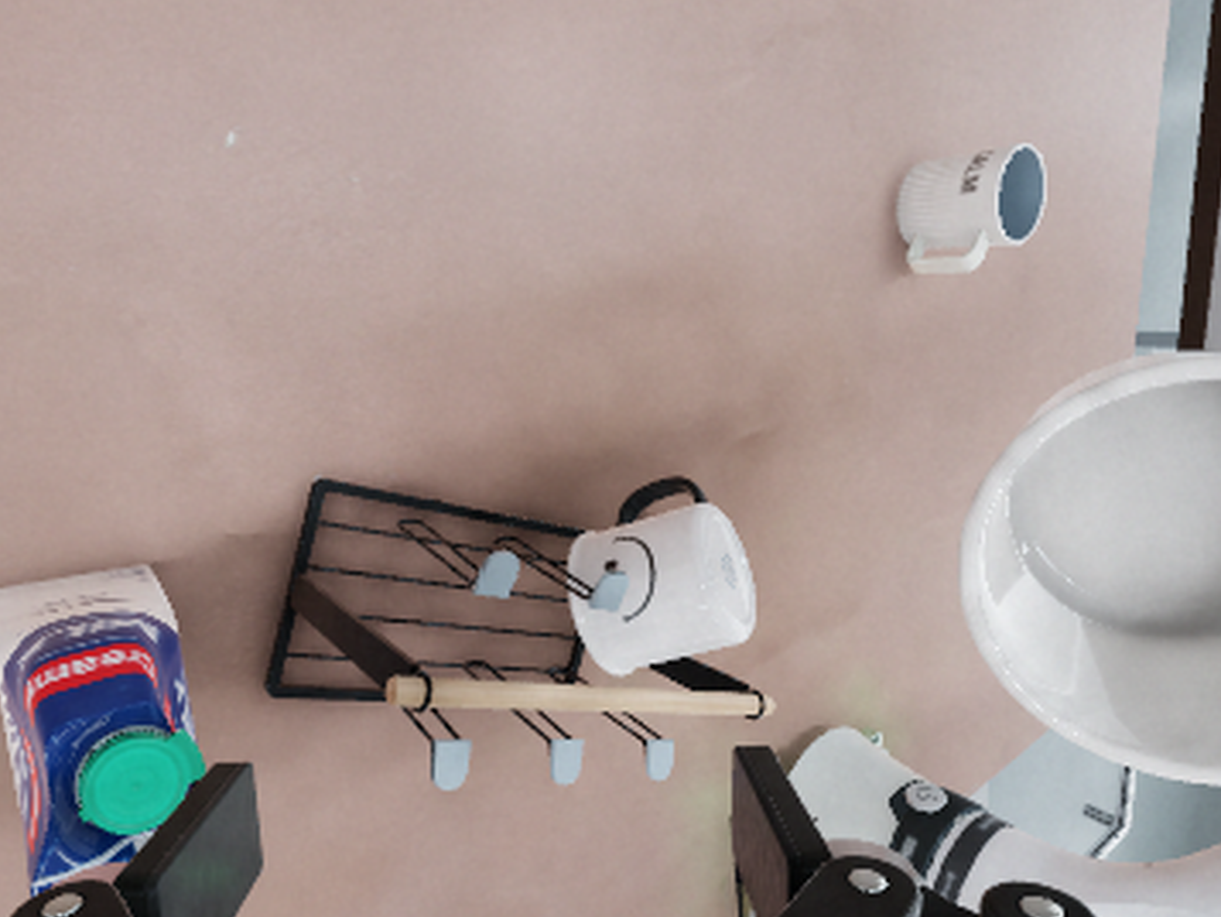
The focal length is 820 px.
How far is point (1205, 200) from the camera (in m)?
1.169
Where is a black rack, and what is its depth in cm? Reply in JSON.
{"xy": [374, 655], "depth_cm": 38.5}
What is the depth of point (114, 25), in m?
0.386
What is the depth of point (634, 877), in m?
0.721
